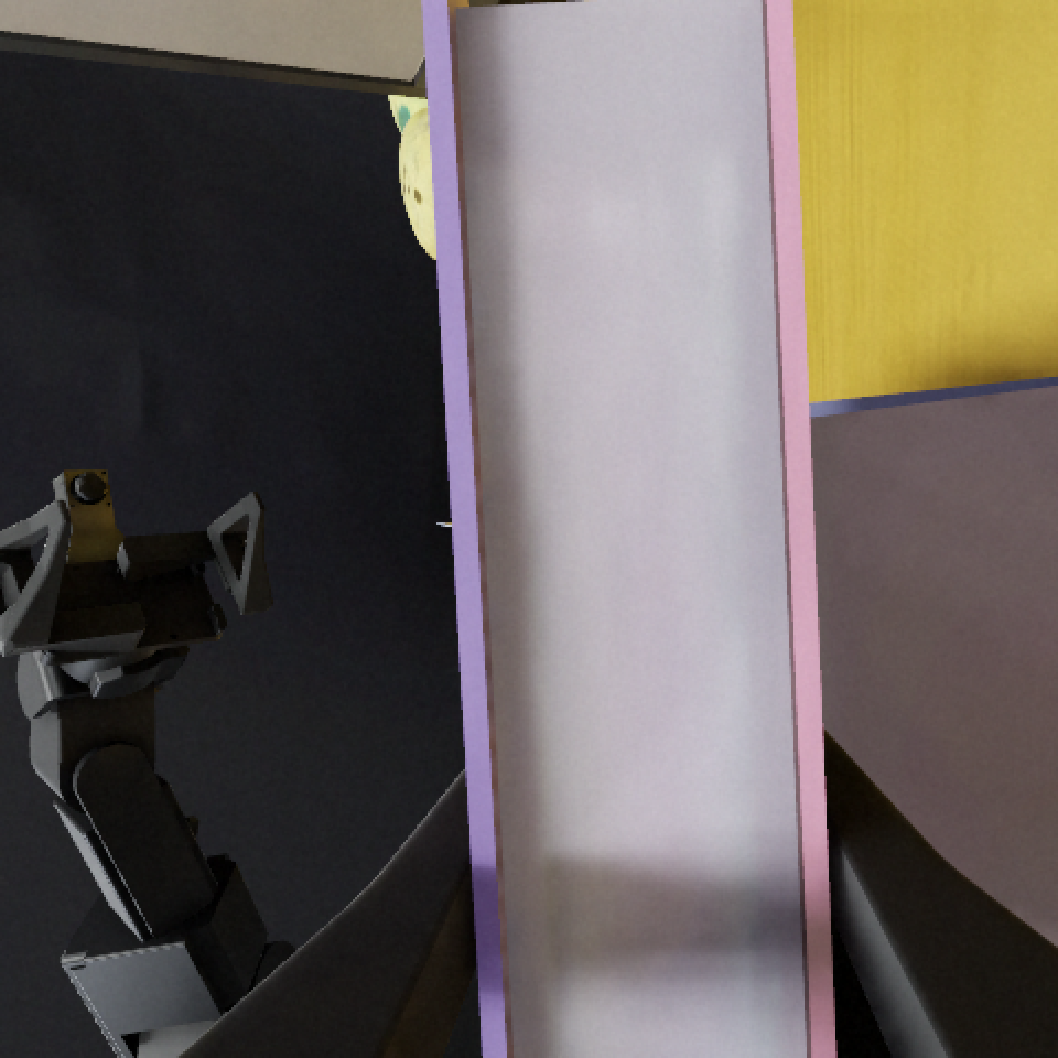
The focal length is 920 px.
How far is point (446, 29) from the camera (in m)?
0.072
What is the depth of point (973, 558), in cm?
24.3
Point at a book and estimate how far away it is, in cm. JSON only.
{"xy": [688, 384], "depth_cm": 7.6}
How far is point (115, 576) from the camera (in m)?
0.570
